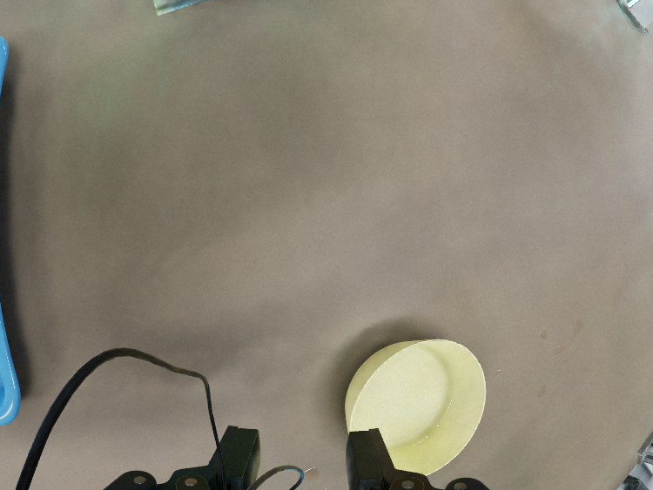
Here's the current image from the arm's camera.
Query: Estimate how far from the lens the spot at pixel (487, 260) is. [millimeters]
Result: 306 millimeters
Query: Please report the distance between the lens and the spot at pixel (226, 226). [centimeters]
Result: 24.5 centimeters
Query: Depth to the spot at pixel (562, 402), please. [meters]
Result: 0.336 meters
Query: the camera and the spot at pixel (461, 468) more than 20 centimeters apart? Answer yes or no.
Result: yes
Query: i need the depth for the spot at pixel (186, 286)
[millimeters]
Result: 235 millimeters
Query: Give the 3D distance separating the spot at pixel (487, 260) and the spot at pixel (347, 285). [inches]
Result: 5.6 inches
